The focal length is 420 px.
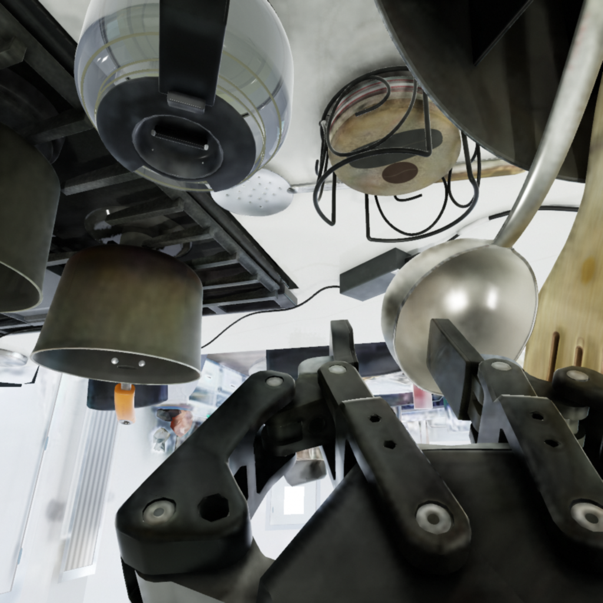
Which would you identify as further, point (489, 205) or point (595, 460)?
point (489, 205)

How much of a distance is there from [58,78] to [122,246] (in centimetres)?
21.0

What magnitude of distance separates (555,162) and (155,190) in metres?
0.424

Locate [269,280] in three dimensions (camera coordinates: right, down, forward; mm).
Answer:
(-46, -30, 605)

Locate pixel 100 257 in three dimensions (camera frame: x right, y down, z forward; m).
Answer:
(-0.223, -0.049, 0.471)

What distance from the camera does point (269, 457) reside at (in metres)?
0.122

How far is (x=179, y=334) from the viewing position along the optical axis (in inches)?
18.75

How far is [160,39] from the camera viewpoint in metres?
0.184

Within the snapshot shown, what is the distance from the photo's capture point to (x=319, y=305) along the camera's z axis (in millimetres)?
747

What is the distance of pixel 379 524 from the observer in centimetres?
7.6

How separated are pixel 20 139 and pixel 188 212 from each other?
154 millimetres

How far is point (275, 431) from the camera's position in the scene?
4.65 inches

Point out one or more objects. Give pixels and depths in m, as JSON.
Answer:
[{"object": "metal ladle", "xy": [446, 288], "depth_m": 0.214}, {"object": "dark saucepan", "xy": [132, 335], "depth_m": 0.439}, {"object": "glass coffee pot", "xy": [230, 68], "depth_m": 0.217}, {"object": "cast iron grate", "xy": [234, 254], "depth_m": 0.524}]

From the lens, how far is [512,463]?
3.52 inches

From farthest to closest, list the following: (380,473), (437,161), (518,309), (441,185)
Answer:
1. (441,185)
2. (437,161)
3. (518,309)
4. (380,473)

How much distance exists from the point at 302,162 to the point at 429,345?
0.923 feet

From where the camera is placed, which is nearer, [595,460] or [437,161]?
[595,460]

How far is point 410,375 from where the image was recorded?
19.4 cm
